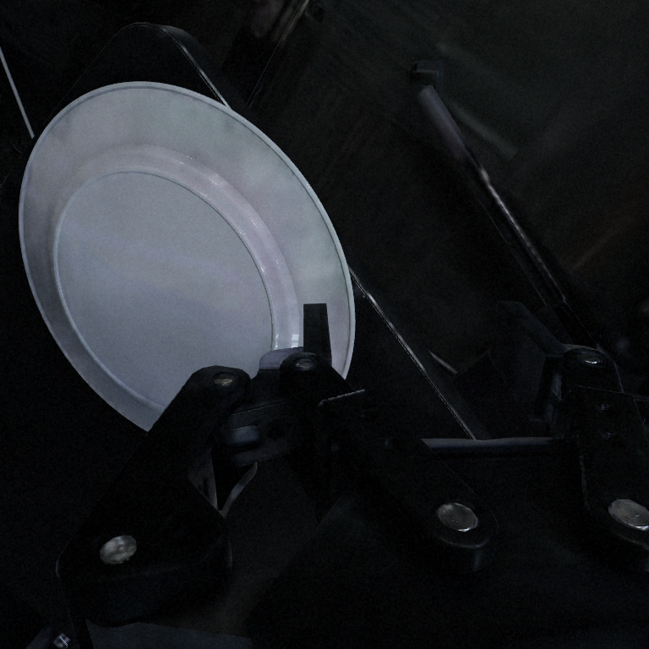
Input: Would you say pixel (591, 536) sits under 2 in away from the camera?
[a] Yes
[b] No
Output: b
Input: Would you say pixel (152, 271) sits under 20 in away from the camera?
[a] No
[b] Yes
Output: b
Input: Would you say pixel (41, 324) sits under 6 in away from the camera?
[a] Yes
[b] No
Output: b
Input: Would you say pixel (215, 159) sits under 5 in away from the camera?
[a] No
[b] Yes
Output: a
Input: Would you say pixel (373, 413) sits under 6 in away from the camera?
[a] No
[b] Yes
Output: b
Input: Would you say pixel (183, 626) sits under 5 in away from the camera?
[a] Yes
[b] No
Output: a
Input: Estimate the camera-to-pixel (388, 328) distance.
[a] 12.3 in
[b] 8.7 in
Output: b
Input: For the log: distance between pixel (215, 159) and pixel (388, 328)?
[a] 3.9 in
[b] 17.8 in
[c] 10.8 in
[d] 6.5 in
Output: a
